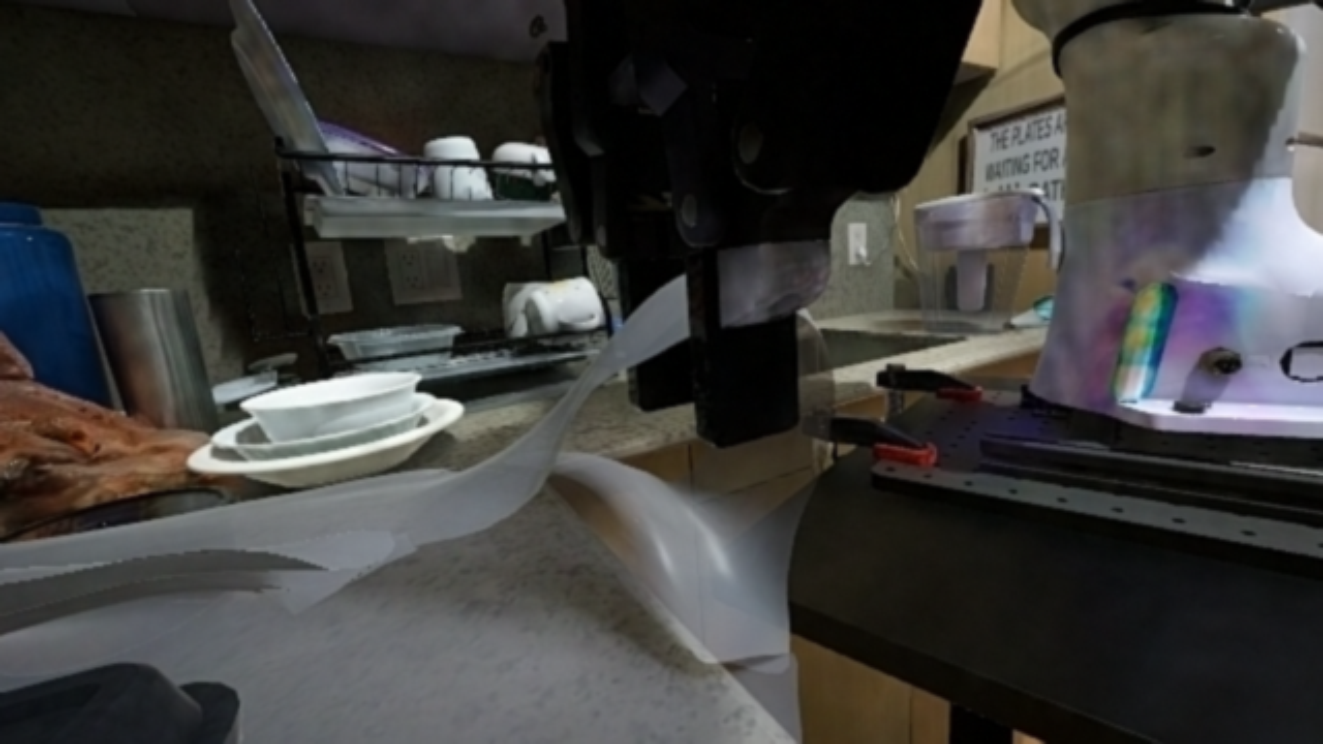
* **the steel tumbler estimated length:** 14 centimetres
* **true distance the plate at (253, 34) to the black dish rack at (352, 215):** 21 centimetres
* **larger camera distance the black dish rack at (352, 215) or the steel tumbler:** the black dish rack
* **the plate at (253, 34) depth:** 59 centimetres
